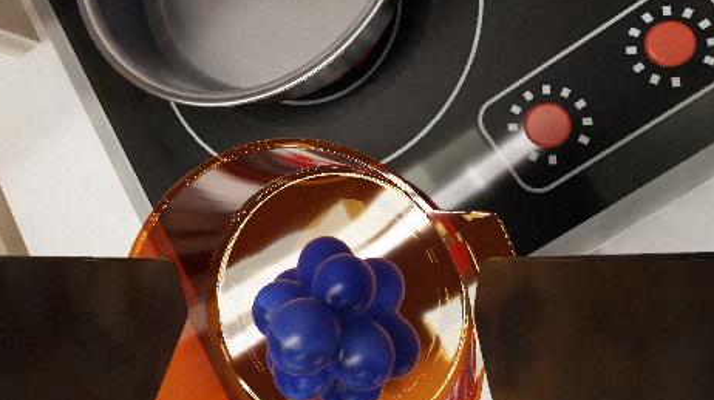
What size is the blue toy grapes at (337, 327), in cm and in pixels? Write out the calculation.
True size ≈ 4.0 cm
Edge pixels: (276, 387), (398, 269)
Apparent size = √((398 − 276)² + (387 − 269)²) = 170 px
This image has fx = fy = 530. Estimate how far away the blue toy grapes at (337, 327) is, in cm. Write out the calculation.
Depth = focal length × true size ÷ apparent size = 530 × 4.0 ÷ 170 = 12.5 cm
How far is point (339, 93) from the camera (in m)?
0.157
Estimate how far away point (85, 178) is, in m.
0.180
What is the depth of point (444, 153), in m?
0.148
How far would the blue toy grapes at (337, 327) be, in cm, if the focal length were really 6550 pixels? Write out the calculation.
Depth = focal length × true size ÷ apparent size = 6550 × 4.0 ÷ 170 = 154.1 cm
